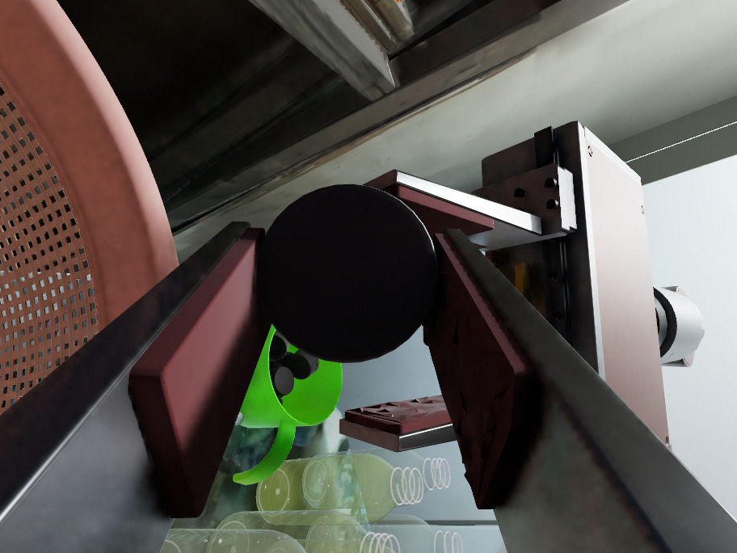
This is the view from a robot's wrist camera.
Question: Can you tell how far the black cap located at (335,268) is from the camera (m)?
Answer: Around 0.064 m.

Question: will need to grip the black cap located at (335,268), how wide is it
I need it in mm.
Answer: It's about 31 mm across.

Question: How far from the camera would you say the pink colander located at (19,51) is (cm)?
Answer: About 14.3 cm.

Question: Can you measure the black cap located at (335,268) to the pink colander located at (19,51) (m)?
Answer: They're about 0.175 m apart.

